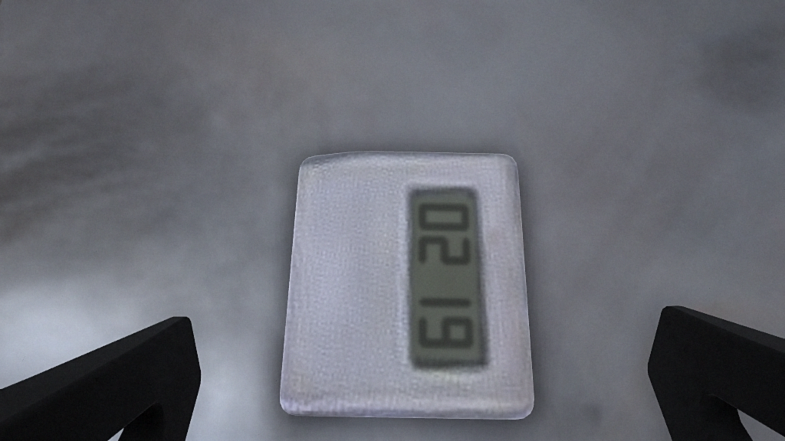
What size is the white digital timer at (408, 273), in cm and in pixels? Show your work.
True size ~ 5.8 cm
Opposite edges: (406, 417), (411, 151)
Apparent size = sqrt((411 - 406)**2 + (417 - 151)**2) = 266 px
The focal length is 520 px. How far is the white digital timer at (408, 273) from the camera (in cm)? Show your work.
Depth = focal length * true size / apparent size = 520 * 5.8 / 266 = 11.3 cm
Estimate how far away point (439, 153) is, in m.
0.123
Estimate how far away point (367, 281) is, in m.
0.112
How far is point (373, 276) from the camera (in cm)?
11.2
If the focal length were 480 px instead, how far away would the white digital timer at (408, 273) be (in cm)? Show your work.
Depth = focal length * true size / apparent size = 480 * 5.8 / 266 = 10.5 cm
